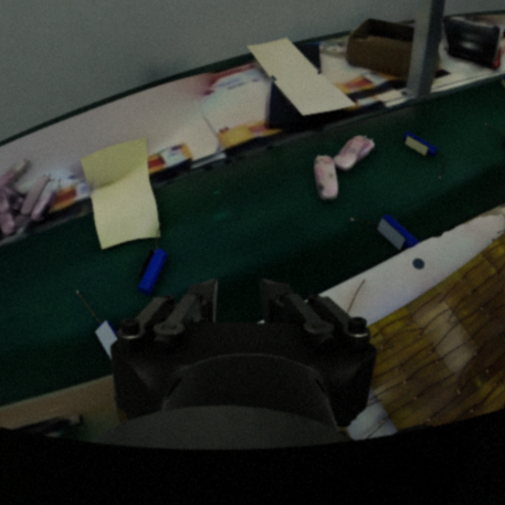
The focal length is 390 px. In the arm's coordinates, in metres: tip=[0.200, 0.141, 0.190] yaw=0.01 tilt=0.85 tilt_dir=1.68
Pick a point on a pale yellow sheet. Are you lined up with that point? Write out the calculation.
Pale yellow sheet: at (127, 186)
Going straight down, the gripper lands at: (252, 357)
Gap right in the picture: about -0.199 m
Gap up in the picture: about 0.321 m
Picture right, in the arm's axes = (cos(yaw), sin(yaw)) = (cos(0.01), sin(0.01)) = (1.000, 0.010)
Picture up, in the arm's axes = (-sin(yaw), cos(yaw)) = (-0.010, 1.000)
Move = gap right * picture right + gap up * picture up = -0.199 * (1.000, 0.010) + 0.321 * (-0.010, 1.000) = (-0.202, 0.319) m
Target = tip + move = (0.200, 0.141) + (-0.202, 0.319) = (-0.002, 0.460) m
Distance to move = sqrt((-0.202)^2 + 0.319^2) = 0.378 m
Lined up (within 0.02 m)? 0.378 >= 0.02, so no
